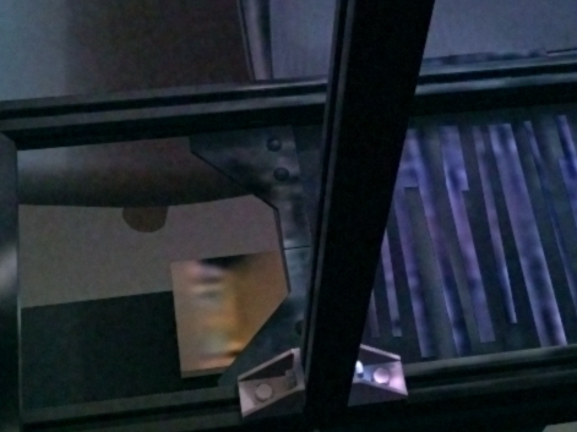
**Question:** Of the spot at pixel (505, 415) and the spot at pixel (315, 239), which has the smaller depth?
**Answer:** the spot at pixel (315, 239)

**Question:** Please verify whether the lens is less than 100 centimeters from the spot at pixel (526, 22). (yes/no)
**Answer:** yes

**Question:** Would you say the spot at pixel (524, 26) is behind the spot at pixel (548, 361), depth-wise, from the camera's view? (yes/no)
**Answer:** yes

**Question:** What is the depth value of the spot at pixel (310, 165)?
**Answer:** approx. 58.3 centimeters

